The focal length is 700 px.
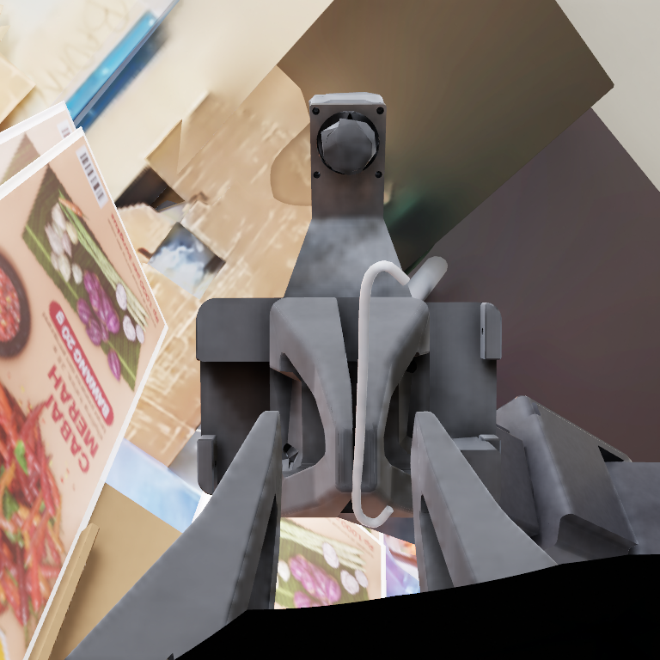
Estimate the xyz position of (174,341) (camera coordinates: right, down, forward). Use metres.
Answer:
(-0.292, 0.022, 1.313)

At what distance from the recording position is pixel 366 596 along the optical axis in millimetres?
398

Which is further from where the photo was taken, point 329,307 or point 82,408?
point 82,408

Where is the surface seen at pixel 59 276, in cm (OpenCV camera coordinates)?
(-12.5, -2.5, 32.3)

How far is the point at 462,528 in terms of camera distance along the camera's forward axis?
9.3cm

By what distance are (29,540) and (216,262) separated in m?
1.14

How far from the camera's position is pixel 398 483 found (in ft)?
0.60

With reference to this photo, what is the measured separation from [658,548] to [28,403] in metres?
0.40

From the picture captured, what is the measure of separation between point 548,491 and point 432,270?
1.54m

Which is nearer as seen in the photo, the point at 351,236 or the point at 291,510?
the point at 291,510

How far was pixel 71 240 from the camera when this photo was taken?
1.127 feet

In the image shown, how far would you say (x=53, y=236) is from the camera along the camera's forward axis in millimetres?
326

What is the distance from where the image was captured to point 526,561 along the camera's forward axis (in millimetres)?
86

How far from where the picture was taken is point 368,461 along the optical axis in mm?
145

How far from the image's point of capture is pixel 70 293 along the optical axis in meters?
0.33

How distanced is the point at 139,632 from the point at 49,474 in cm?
22.3

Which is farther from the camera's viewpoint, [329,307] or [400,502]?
[329,307]
